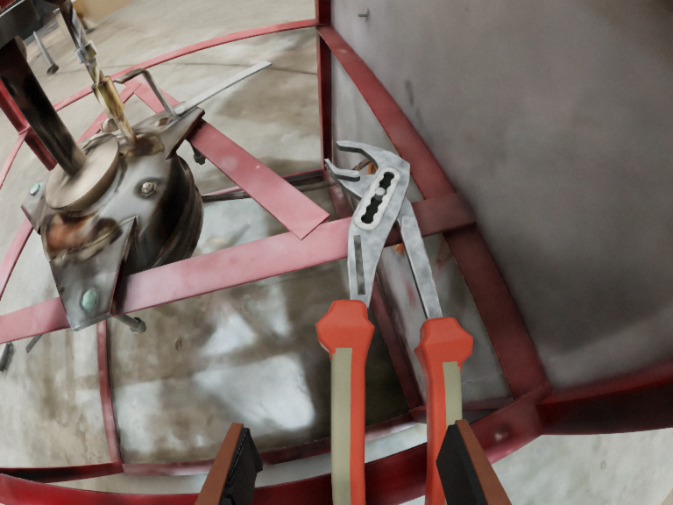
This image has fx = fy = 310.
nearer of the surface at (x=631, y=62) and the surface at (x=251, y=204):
The surface at (x=631, y=62).
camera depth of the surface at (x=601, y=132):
94 mm.
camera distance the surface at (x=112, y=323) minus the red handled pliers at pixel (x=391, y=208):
328 mm.
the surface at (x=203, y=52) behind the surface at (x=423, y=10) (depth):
871 mm.
